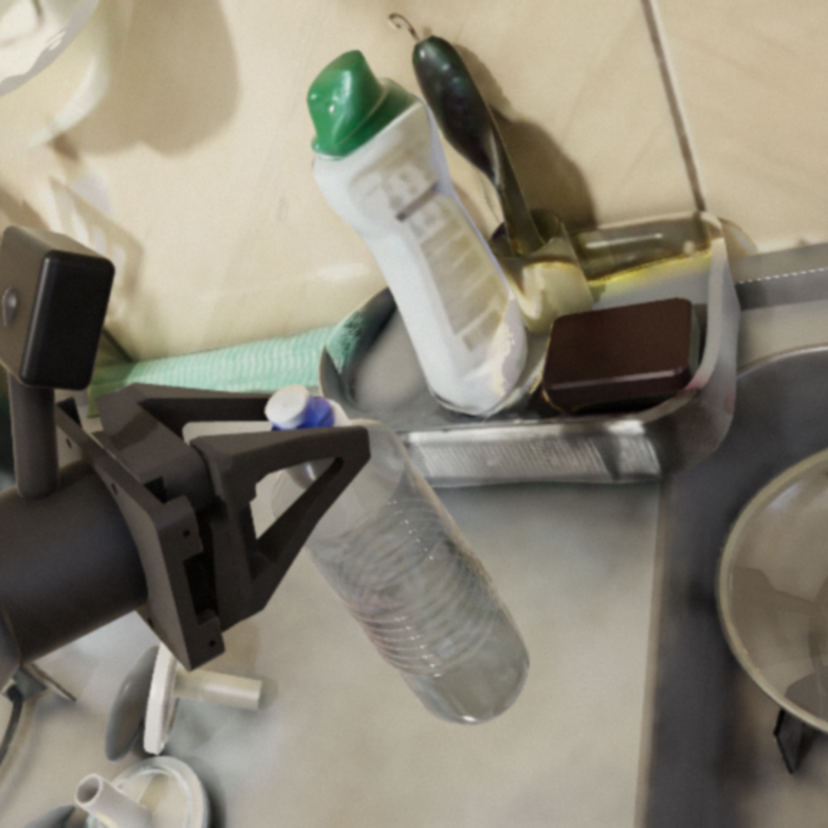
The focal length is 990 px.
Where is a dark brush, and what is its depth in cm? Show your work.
Pixel: (454, 117)
Edges: (446, 140), (493, 117)
Size in the image = sqrt((493 - 446)**2 + (140 - 117)**2) = 52 px
Real size ~ 2.8 cm
Distance = focal length * real size / size in the image = 990 * 2.8 / 52 = 53.3 cm
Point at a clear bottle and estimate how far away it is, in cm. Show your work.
Pixel: (450, 670)
Edges: (351, 616), (467, 540)
Size in the image = sqrt((467 - 351)**2 + (616 - 540)**2) = 139 px
Real size ~ 6.1 cm
Distance = focal length * real size / size in the image = 990 * 6.1 / 139 = 43.4 cm
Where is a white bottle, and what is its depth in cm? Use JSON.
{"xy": [483, 354], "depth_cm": 55.0}
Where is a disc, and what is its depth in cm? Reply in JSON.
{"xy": [131, 705], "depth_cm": 56.8}
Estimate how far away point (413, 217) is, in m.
0.495
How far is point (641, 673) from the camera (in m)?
0.487
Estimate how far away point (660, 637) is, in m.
0.498
